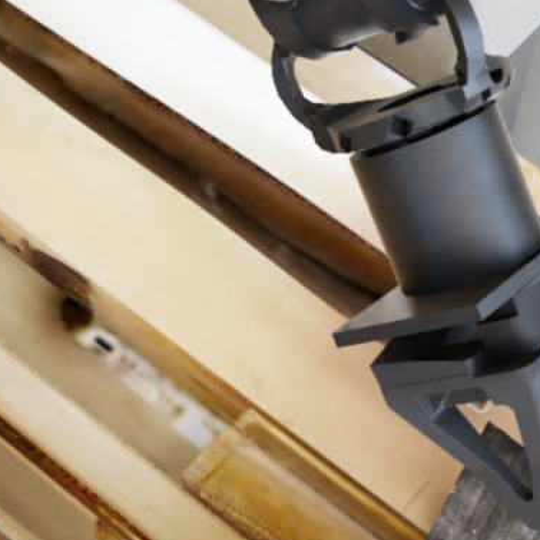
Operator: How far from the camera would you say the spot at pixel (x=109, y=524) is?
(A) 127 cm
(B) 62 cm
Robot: B
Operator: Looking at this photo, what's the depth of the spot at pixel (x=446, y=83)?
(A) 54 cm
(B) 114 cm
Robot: A
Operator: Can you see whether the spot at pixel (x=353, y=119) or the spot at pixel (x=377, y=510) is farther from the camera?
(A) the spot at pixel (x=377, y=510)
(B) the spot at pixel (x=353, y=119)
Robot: A
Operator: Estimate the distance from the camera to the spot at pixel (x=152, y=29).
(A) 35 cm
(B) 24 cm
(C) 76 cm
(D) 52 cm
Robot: C
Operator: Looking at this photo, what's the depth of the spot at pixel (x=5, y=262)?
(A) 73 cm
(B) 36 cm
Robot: A
